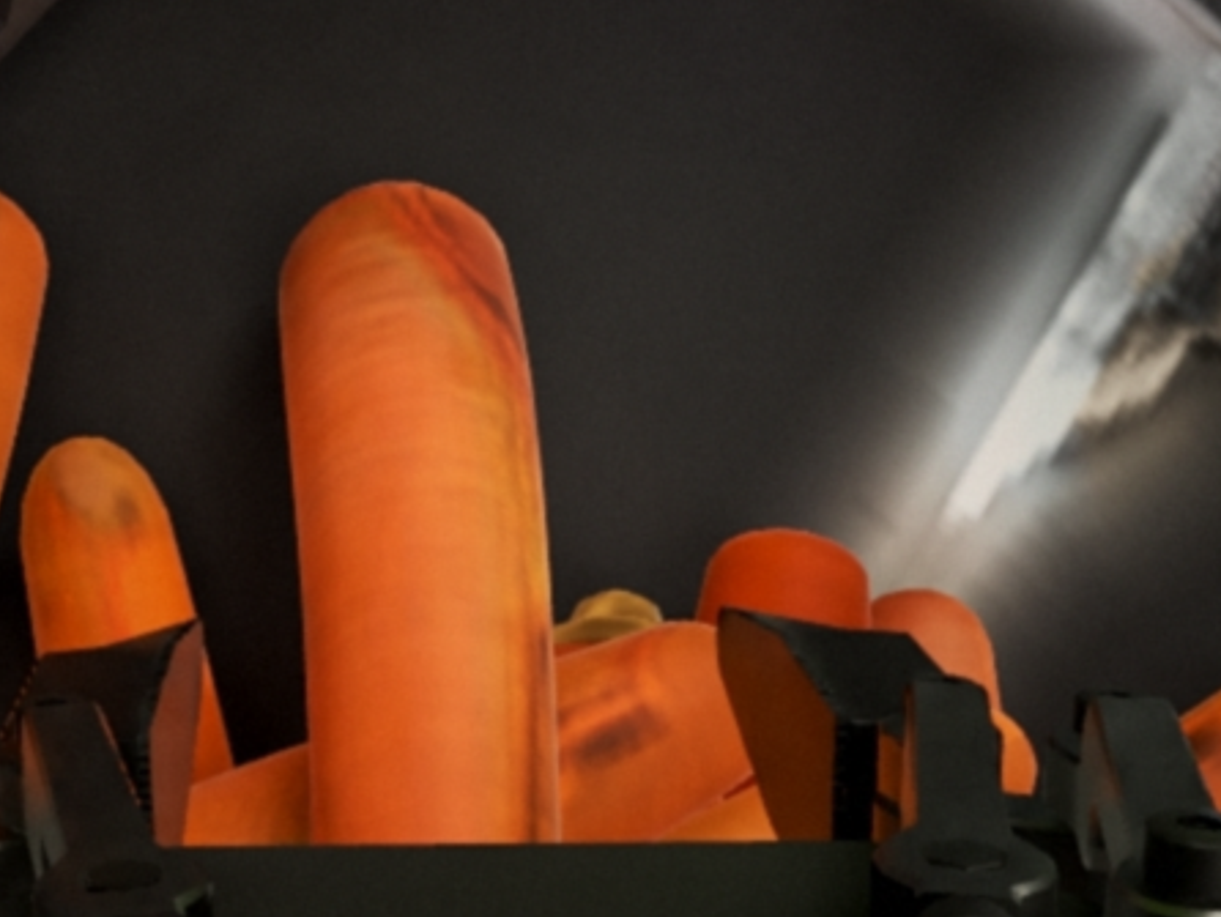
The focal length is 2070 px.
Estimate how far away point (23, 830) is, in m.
0.17
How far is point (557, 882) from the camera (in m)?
0.14
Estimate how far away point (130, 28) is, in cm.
34.7
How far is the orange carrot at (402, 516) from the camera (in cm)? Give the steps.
Real size ≈ 3.3 cm
Edges: (296, 523), (544, 508)
Size in pixels = √((544 − 296)² + (523 − 508)²) = 248 px
Distance from the camera = focal length × real size ÷ size in pixels = 2070 × 3.3 ÷ 248 = 27.5 cm
